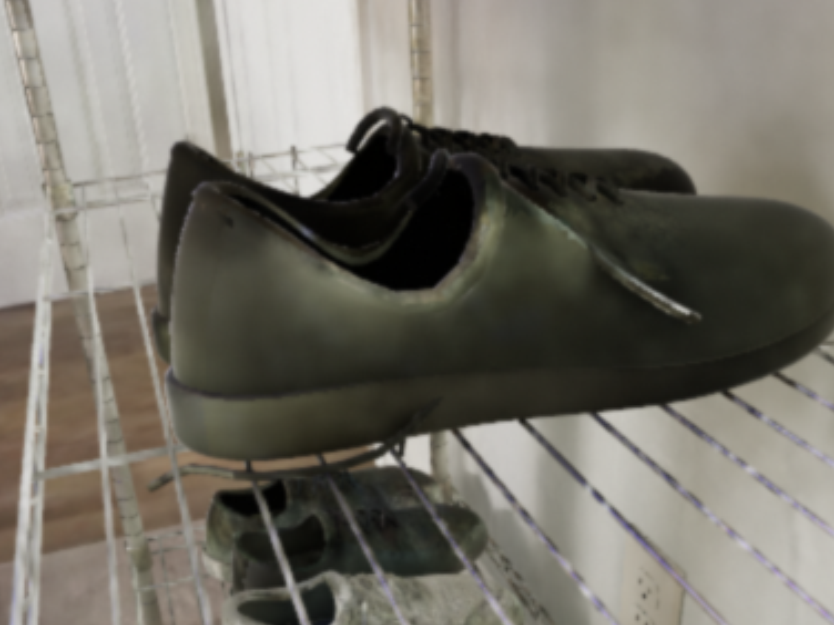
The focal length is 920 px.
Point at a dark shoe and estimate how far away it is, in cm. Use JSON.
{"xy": [489, 264], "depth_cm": 34.7}
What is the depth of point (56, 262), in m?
2.354
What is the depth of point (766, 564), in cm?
29.8
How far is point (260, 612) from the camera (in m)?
0.879
